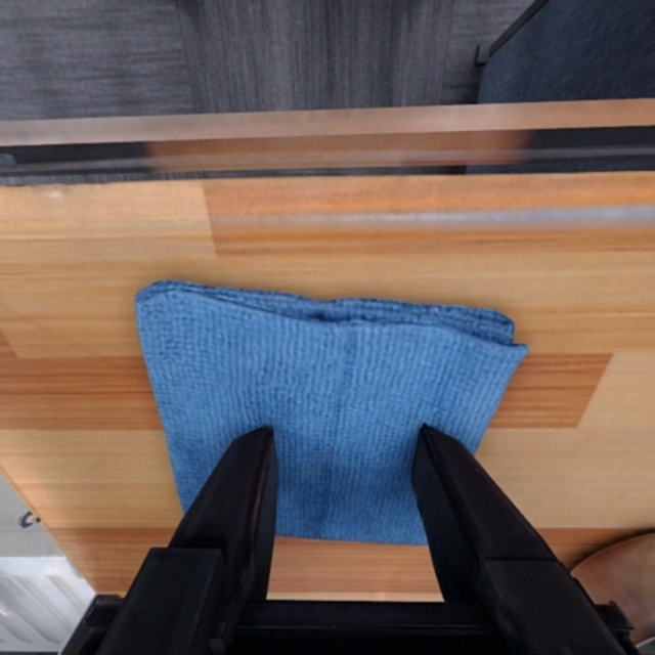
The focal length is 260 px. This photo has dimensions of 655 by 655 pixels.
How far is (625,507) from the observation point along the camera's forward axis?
111 millimetres

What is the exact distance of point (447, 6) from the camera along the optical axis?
0.47 m

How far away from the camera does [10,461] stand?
103 millimetres

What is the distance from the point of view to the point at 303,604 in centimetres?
4.9

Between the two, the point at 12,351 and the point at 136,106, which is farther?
the point at 136,106

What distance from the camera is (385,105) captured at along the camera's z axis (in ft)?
1.74

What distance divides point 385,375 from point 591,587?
0.15 m

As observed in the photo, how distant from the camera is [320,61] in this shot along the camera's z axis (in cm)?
50.4

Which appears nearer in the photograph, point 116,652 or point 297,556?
point 116,652

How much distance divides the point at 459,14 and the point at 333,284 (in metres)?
0.73

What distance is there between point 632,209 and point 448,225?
44 mm

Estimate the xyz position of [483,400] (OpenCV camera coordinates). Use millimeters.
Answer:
(46, 22, 78)

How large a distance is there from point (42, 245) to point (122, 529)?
0.423ft

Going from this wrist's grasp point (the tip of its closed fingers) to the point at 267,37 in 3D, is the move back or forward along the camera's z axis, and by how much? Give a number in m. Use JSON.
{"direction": "forward", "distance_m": 0.403}

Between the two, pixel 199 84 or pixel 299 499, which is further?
pixel 199 84

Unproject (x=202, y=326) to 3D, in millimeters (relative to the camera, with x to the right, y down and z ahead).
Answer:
(-33, 0, 68)

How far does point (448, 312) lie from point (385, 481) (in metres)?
0.06

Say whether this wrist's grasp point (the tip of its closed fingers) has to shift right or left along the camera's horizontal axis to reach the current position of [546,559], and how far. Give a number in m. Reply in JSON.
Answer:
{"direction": "right", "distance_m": 0.036}

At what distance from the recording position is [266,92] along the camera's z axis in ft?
1.72

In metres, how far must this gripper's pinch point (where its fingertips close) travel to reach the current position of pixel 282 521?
0.05

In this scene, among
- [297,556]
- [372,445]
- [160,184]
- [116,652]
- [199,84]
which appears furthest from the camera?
[199,84]

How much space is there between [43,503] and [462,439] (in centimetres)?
17.5

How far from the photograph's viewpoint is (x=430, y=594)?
14.4 cm

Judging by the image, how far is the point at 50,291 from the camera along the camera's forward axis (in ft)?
0.24

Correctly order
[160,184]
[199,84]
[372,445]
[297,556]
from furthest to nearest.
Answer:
[199,84] > [297,556] > [372,445] > [160,184]

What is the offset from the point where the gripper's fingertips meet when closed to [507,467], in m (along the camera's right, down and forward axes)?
(0.064, 0.014, 0.015)

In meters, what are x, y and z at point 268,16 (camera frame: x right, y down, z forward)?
(-0.108, -0.570, 0.479)
